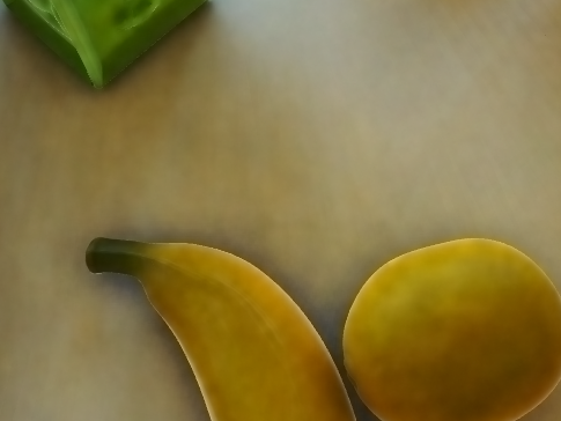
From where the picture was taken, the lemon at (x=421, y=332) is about 0.162 m away.
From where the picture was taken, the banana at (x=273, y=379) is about 0.172 m away.
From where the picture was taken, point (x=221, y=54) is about 0.249 m away.
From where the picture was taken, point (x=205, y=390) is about 0.180 m away.
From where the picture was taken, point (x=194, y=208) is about 0.229 m away.
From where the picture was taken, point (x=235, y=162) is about 0.234 m away.
